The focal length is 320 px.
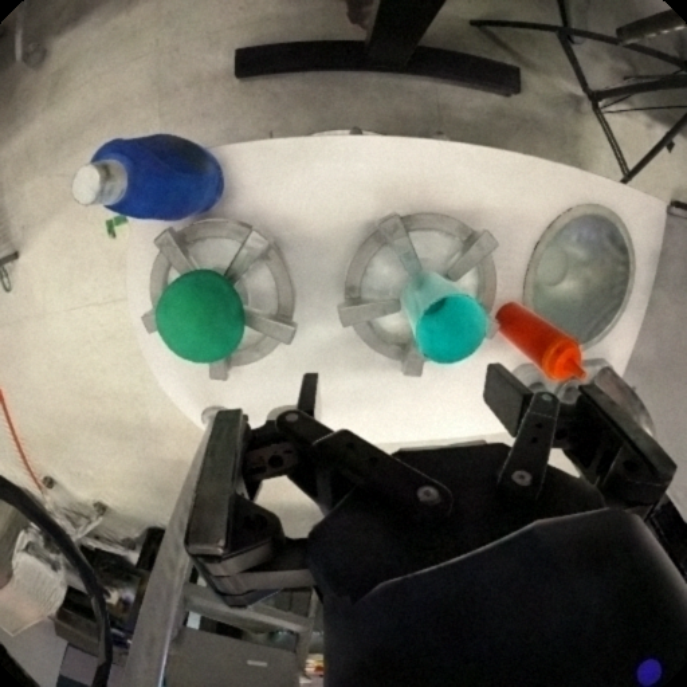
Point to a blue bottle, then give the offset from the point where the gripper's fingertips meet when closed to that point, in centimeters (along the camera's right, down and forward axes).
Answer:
(153, 163), offset (-13.0, -11.1, -3.8)

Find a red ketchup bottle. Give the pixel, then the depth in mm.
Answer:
(536,338), 215 mm

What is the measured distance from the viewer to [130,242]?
23.2 cm

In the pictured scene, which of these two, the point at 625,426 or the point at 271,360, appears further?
the point at 271,360

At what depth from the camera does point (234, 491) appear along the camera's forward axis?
74 mm

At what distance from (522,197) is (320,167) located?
169 mm

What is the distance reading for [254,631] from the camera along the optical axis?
3.083ft

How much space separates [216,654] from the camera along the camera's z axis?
0.563 m

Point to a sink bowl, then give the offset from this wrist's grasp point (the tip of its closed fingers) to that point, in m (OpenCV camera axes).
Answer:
(595, 263), offset (0.267, -0.111, 0.124)

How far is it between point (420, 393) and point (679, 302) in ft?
1.080

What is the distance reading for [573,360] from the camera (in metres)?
0.189

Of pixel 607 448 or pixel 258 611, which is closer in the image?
pixel 607 448

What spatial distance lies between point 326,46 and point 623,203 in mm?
588

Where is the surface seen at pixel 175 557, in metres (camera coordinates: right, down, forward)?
(-0.121, 0.154, 0.175)

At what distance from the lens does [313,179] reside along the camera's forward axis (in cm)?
22.0

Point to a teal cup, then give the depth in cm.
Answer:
(446, 321), 24.0 cm

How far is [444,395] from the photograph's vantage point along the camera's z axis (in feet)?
1.043

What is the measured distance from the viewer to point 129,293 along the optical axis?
254 mm

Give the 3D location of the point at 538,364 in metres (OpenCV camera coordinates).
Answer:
(0.146, 0.016, 0.211)

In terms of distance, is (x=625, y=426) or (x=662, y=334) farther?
(x=662, y=334)

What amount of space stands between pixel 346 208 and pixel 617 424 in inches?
8.64
